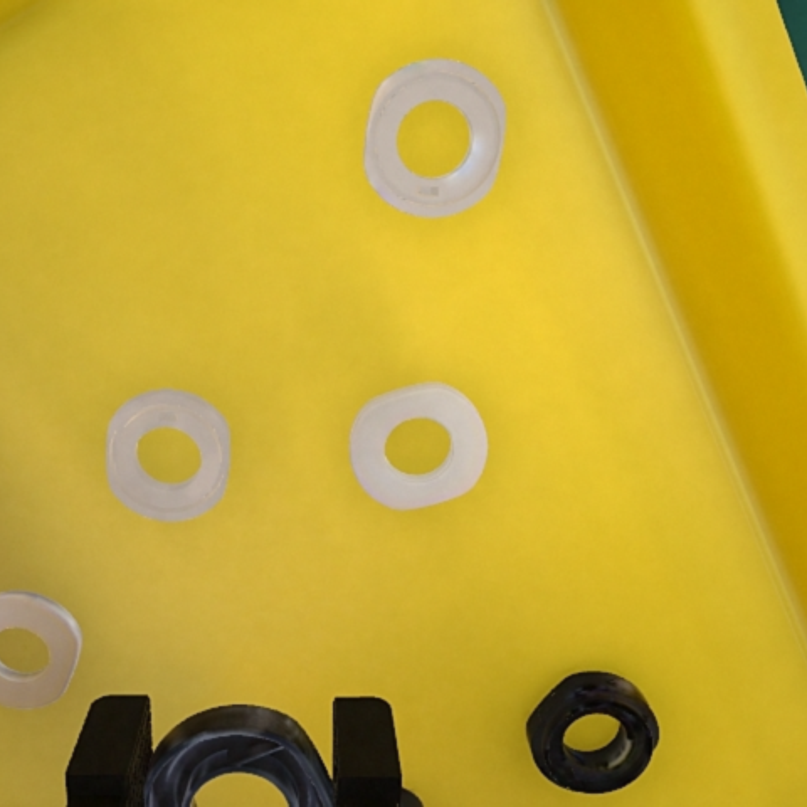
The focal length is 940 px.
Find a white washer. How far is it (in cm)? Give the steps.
Position in the image: (459, 429)
Edges: (351, 462), (485, 429)
Apparent size = √((485 − 351)² + (462 − 429)²) = 138 px
Actual size ≈ 2.7 cm
Distance = focal length × actual size / apparent size = 940 × 2.7 / 138 = 18.4 cm
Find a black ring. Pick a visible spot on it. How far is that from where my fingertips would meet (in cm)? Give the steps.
Where the fingertips would meet: pixel (241, 764), depth ≈ 13.0 cm
Black ring: pixel (237, 740), depth ≈ 12.8 cm
Ahead = object depth − fingertip depth = 12.8 − 13.0 = -0.2 cm
Right of the fingertips ≈ 0.0 cm
Down from the fingertips ≈ -0.4 cm
Distance = √(ahead² + right² + down²) = √((-0.2)² + 0.0² + (-0.4)²) = 0.4 cm
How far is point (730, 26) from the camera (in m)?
0.137
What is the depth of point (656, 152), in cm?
15.8
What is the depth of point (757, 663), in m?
0.202
